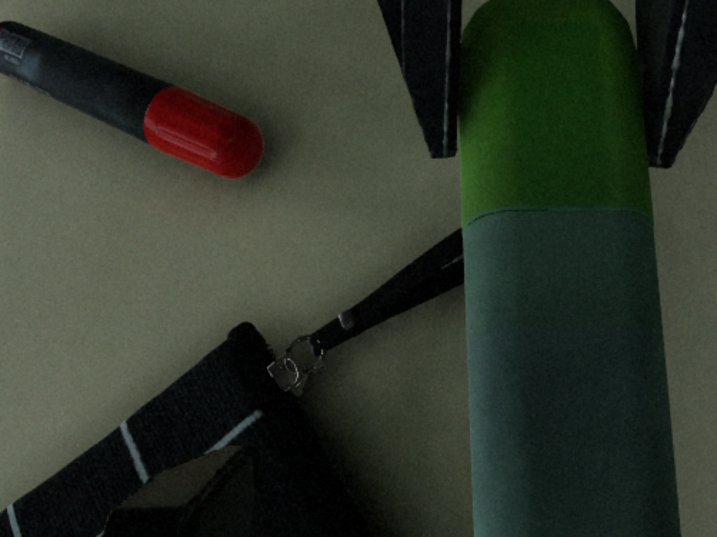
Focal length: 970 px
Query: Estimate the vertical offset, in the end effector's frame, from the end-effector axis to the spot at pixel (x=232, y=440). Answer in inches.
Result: The up/down move of the end effector in its own frame that lines it up with the spot at pixel (x=232, y=440) is 2.5in down.
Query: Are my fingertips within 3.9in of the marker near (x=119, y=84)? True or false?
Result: False
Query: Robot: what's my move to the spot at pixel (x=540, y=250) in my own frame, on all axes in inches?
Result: Roughly 0.2in to the right, 0.5in up and 1.1in forward.
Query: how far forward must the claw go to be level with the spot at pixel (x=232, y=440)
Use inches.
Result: 4.0in.
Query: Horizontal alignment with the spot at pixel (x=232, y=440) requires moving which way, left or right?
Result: Left, I think.
